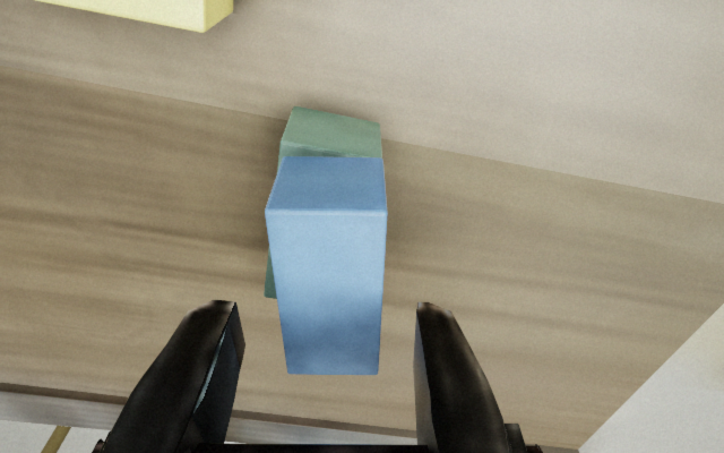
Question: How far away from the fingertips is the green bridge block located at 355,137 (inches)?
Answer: The distance from the fingertips to the green bridge block located at 355,137 is 2.3 inches.

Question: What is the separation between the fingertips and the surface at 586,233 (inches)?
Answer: The surface at 586,233 is located 4.3 inches from the end effector's fingertips.

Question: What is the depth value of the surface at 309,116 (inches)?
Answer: The surface at 309,116 has a depth from the camera of 5.4 inches.

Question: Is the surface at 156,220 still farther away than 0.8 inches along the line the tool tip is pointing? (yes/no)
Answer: Yes.

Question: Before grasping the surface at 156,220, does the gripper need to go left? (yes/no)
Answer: Yes.

